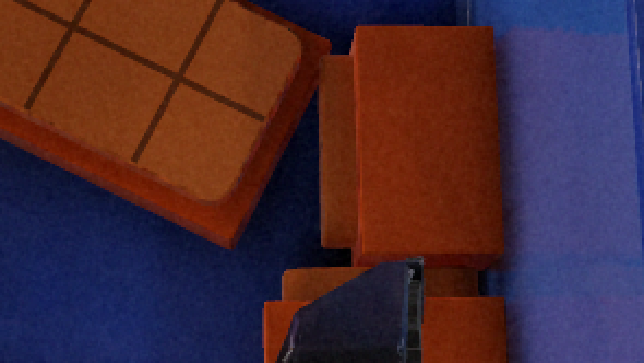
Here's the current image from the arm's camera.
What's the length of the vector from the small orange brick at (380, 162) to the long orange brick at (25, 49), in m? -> That's roughly 0.050 m.
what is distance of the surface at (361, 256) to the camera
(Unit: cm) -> 16.6 cm or so.
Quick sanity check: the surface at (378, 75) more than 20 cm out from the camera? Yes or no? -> no
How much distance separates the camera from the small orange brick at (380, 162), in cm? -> 16.7 cm, roughly.
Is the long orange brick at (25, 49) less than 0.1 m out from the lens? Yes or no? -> no
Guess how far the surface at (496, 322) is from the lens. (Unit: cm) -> It's roughly 16.3 cm from the lens.
